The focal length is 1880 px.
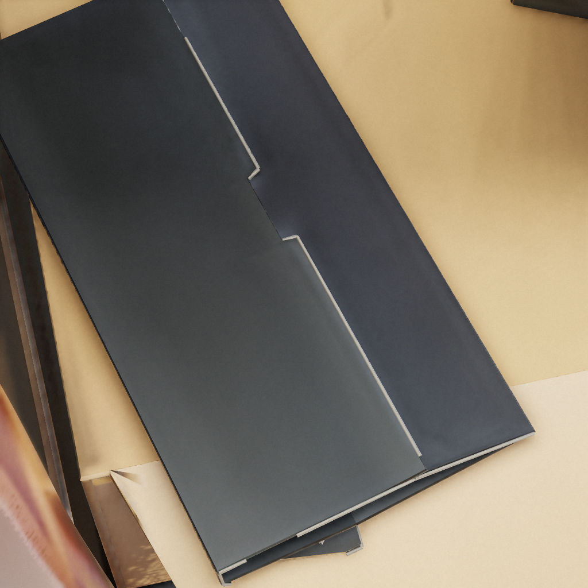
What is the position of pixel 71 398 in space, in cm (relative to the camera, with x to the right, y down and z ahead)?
(-5.6, 2.7, 47.5)

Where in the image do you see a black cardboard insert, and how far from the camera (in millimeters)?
(301, 375), 463 millimeters

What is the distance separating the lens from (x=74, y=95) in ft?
1.639

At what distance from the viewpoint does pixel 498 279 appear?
48.8 cm

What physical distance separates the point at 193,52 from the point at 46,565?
17.9cm

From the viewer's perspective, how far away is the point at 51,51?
1.659 feet

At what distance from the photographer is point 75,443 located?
470mm

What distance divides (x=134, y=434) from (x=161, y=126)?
0.083 meters

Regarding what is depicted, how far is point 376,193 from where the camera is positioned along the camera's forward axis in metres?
0.493

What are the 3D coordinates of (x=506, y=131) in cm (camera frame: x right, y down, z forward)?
(5.7, -4.4, 50.7)

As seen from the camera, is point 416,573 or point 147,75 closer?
point 416,573

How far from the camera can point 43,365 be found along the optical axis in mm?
596

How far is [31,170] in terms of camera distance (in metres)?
0.490

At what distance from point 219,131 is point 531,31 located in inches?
3.73

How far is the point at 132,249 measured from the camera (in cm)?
47.9

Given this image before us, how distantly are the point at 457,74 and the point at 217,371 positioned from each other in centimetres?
11.4

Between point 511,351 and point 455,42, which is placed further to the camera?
point 455,42

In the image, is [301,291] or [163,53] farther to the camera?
[163,53]
